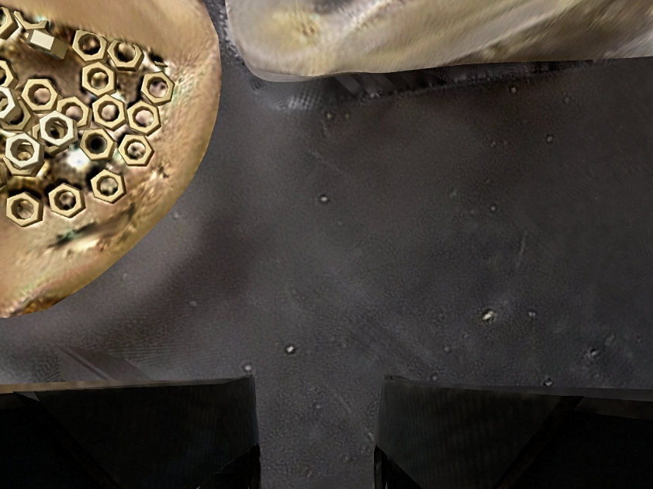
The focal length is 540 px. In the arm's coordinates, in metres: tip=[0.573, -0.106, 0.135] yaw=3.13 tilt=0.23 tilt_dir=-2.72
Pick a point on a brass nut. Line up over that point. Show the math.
Brass nut: at (11, 76)
Going straight down, the gripper lands at: (260, 320)
Offset right in the image ≈ -0.062 m
Offset up in the image ≈ 0.065 m
Image right, in the arm's axes = (cos(yaw), sin(yaw)) = (cos(3.13), sin(3.13)) = (-1.000, 0.012)
Image up, in the arm's axes = (-sin(yaw), cos(yaw)) = (-0.012, -1.000)
Move = offset right × image right + offset up × image up = -0.062 × (-1.000, 0.012) + 0.065 × (-0.012, -1.000) = (0.061, -0.066) m
Goal = tip + move = (0.573, -0.106) + (0.061, -0.066) = (0.634, -0.172) m
Distance to move = √(0.061² + (-0.066)²) = 0.090 m
Lined up before the move (within 0.02 m)? 0.090 ≥ 0.02, so no
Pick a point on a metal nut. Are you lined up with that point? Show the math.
Metal nut: at (8, 112)
Going straight down, the gripper lands at: (260, 320)
Offset right in the image ≈ -0.062 m
Offset up in the image ≈ 0.055 m
Image right, in the arm's axes = (cos(yaw), sin(yaw)) = (cos(3.13), sin(3.13)) = (-1.000, 0.012)
Image up, in the arm's axes = (-sin(yaw), cos(yaw)) = (-0.012, -1.000)
Move = offset right × image right + offset up × image up = -0.062 × (-1.000, 0.012) + 0.055 × (-0.012, -1.000) = (0.061, -0.056) m
Goal = tip + move = (0.573, -0.106) + (0.061, -0.056) = (0.634, -0.162) m
Distance to move = √(0.061² + (-0.056)²) = 0.083 m
Lined up (within 0.02 m)? 0.083 ≥ 0.02, so no
